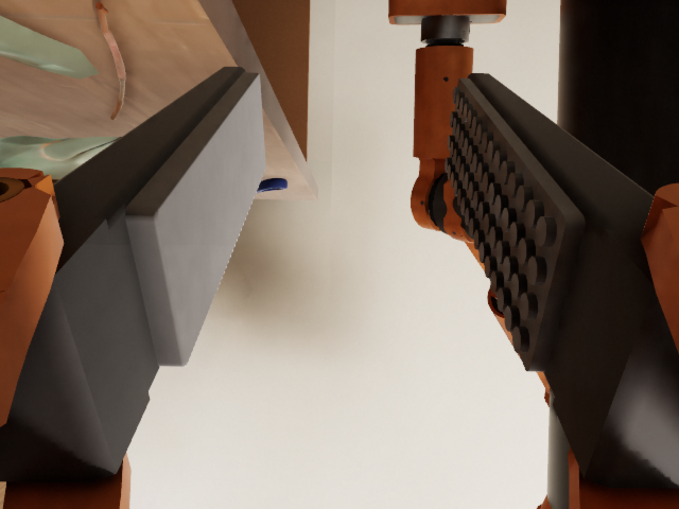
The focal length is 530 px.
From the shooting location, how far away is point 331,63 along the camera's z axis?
1.03 m

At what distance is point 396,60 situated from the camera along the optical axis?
3.382ft

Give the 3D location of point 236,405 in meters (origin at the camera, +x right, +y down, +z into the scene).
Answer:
(-0.203, 0.297, 1.048)

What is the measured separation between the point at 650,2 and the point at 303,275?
2.814 ft

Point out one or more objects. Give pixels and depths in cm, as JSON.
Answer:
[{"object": "thin reddish-brown stick", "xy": [105, 32], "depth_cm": 21.7}]

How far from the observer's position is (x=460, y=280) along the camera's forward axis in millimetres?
1034

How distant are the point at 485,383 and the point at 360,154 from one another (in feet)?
1.69

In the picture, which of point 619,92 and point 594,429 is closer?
point 594,429

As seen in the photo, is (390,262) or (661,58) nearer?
(661,58)

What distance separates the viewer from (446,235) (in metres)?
1.03

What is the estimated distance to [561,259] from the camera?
0.171ft

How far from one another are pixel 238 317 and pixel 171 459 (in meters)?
0.31

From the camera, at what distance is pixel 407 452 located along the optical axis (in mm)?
1041

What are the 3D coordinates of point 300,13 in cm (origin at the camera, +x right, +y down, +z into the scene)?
(-7.1, -44.5, 97.8)

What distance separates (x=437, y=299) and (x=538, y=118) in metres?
0.98

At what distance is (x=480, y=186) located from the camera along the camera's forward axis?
8.5 centimetres

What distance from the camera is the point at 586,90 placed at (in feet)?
0.82
